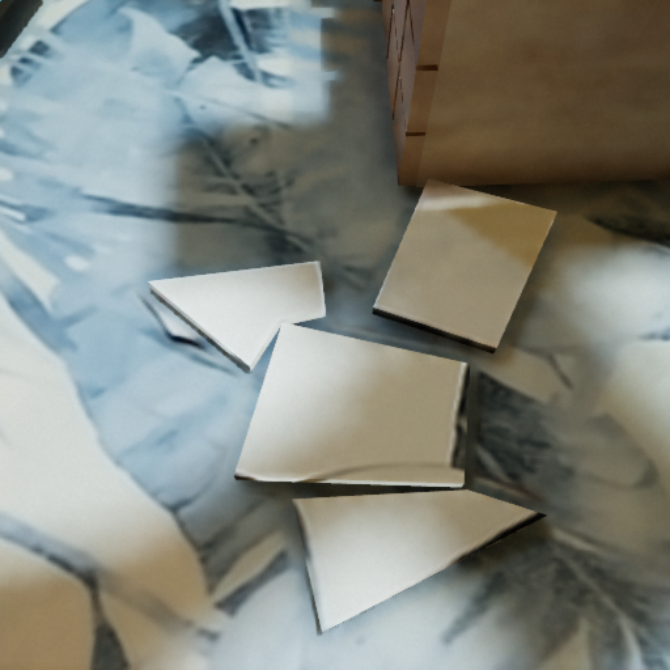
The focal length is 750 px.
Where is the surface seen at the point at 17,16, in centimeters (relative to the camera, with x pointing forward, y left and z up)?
(25.1, 10.6, 10.6)

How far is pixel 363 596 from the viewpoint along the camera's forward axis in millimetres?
183

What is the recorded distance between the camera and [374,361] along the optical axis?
0.676 ft

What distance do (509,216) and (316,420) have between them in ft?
0.278

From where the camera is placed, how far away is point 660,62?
18.7cm

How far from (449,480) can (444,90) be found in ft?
0.328

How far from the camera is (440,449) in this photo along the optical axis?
19.7 cm

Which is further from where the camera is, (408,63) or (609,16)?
(408,63)

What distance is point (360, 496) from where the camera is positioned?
0.192 m

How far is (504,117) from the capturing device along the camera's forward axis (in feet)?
0.668

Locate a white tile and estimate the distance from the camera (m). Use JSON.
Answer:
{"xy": [216, 305], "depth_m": 0.212}

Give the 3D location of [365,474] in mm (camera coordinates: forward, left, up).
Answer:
(194, -8, -36)

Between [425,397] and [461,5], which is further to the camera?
[425,397]

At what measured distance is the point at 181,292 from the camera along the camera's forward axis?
0.701 ft

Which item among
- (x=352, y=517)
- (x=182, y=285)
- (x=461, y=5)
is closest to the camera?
(x=461, y=5)

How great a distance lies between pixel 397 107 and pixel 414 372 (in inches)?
3.20

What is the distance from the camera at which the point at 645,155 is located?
22.3cm
